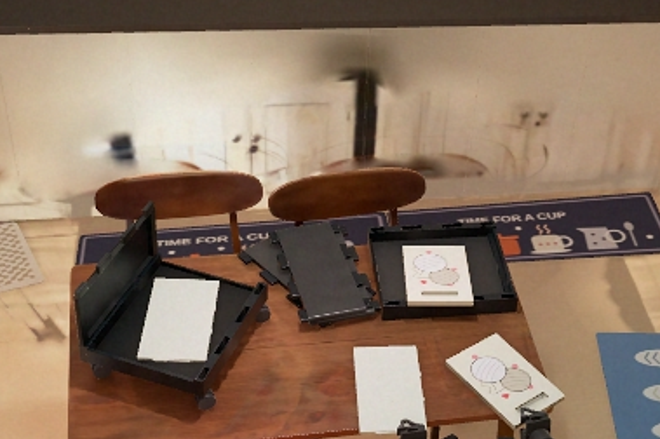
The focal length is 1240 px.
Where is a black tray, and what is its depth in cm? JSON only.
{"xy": [389, 270], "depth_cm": 346.6}
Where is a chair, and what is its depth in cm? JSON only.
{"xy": [175, 187], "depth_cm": 353.7}
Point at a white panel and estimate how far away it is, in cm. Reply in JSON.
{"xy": [397, 373], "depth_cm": 319.4}
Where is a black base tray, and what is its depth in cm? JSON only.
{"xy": [124, 335], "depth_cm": 308.5}
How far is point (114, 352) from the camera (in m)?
3.040
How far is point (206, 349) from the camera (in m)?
3.072
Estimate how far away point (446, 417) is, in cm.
311.5
